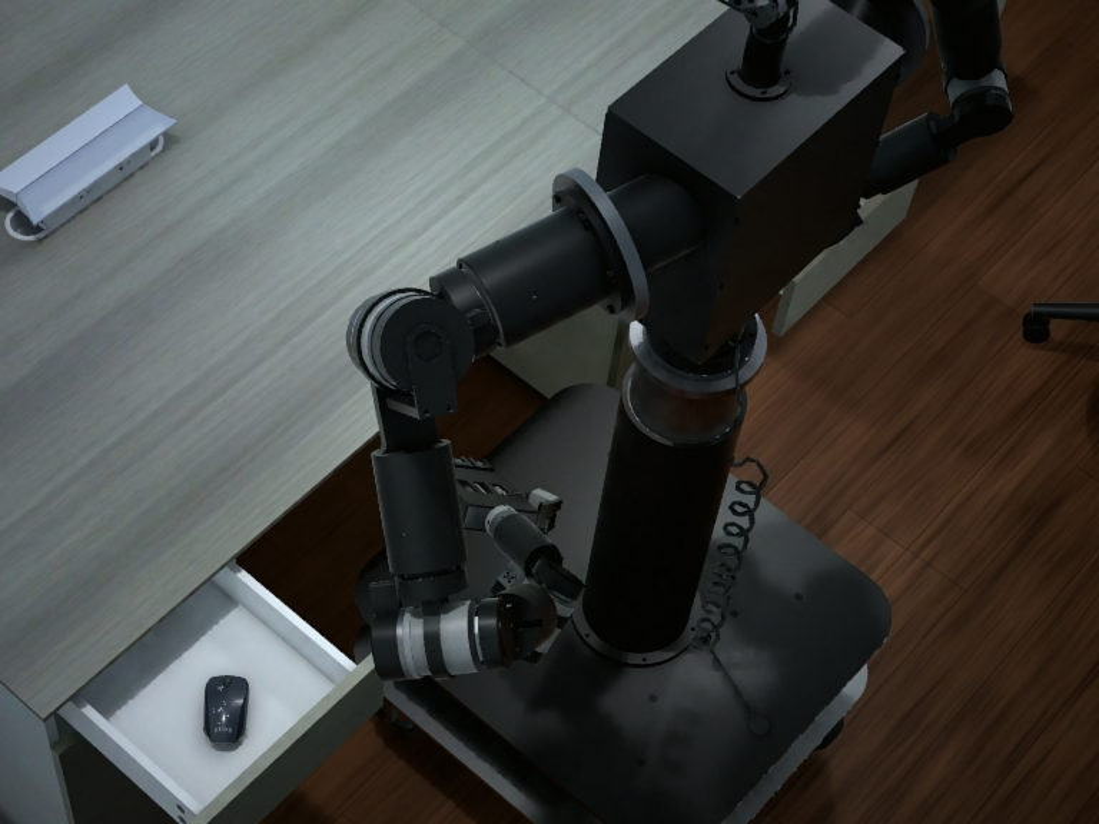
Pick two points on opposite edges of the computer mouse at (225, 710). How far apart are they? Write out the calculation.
True size ≈ 5.5 cm
Edges: (203, 710), (247, 710)
Size in the image = 247 - 203 = 44 px
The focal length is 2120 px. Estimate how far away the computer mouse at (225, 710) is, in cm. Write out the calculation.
Depth = focal length * true size / size in the image = 2120 * 5.5 / 44 = 265.0 cm
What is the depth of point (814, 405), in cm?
379.9
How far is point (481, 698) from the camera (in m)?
2.955
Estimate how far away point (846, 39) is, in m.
2.205
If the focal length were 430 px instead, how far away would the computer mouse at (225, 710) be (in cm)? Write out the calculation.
Depth = focal length * true size / size in the image = 430 * 5.5 / 44 = 53.8 cm
